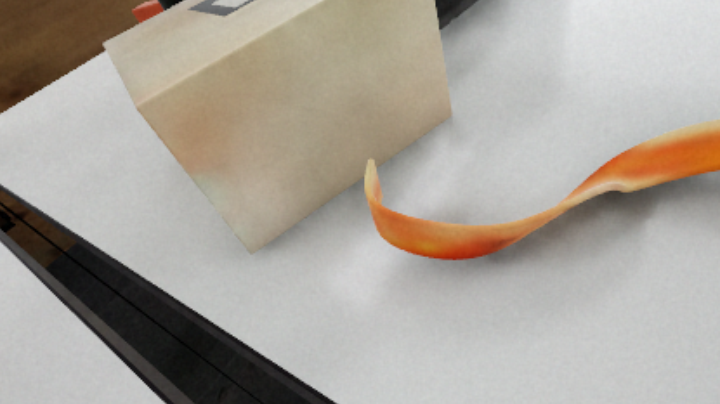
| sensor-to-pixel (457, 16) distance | 231 mm |
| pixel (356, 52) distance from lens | 127 mm |
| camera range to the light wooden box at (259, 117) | 118 mm |
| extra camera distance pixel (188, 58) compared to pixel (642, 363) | 43 mm |
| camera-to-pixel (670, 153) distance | 101 mm |
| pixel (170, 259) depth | 150 mm |
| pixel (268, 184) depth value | 128 mm |
